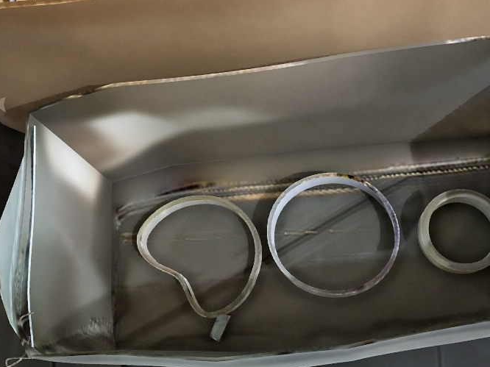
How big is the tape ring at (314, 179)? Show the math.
Actual span: about 8.5 cm
Edges: (267, 235), (399, 235)
Span in the image = 399 - 267 = 132 px
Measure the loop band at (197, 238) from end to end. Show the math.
Actual span: about 8.7 cm
Edges: (167, 203), (247, 297)
Span in the image = sqrt((247 - 167)^2 + (297 - 203)^2) = 123 px
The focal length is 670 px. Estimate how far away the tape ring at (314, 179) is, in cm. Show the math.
Depth = focal length * actual span / span in the image = 670 * 8.5 / 132 = 43.1 cm
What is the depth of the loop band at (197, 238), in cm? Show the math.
Depth = focal length * actual span / span in the image = 670 * 8.7 / 123 = 47.4 cm
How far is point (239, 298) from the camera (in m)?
0.45
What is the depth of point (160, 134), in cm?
42.4
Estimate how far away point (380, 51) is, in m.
0.34
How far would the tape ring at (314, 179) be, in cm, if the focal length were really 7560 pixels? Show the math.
Depth = focal length * actual span / span in the image = 7560 * 8.5 / 132 = 486.8 cm
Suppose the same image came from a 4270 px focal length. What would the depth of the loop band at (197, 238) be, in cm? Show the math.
Depth = focal length * actual span / span in the image = 4270 * 8.7 / 123 = 302.0 cm
